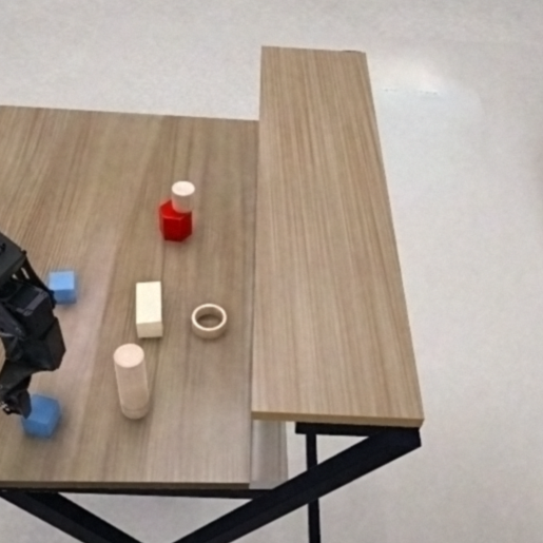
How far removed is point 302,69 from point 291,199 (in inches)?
11.12

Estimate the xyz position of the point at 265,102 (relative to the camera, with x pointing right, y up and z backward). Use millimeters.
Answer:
(-8, 220, -960)

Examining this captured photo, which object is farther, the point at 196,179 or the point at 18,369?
the point at 196,179

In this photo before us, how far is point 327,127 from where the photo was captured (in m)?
0.930

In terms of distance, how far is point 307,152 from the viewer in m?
0.890

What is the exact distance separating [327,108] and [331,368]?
423 mm

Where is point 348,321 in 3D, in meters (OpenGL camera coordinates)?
(0.074, -0.048, -0.705)

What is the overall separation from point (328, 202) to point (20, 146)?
50.4 centimetres

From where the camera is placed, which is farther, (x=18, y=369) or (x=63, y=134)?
(x=63, y=134)

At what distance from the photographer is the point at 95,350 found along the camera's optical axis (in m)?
0.819

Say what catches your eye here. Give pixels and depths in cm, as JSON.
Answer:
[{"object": "blue cube", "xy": [40, 418], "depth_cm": 72.2}, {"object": "short cylinder", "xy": [180, 190], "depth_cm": 91.5}, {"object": "red hexagonal block", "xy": [169, 227], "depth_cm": 93.3}, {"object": "tall wooden cylinder", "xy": [128, 356], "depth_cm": 70.6}, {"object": "white arch block", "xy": [150, 305], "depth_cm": 83.5}]

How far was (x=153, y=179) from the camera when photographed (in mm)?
1035

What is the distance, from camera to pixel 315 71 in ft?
3.355

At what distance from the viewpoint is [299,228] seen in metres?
0.794

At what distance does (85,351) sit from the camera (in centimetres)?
81.7

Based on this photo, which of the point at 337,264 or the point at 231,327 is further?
the point at 231,327

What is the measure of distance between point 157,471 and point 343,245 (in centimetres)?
30.1

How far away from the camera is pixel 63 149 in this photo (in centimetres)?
107.1
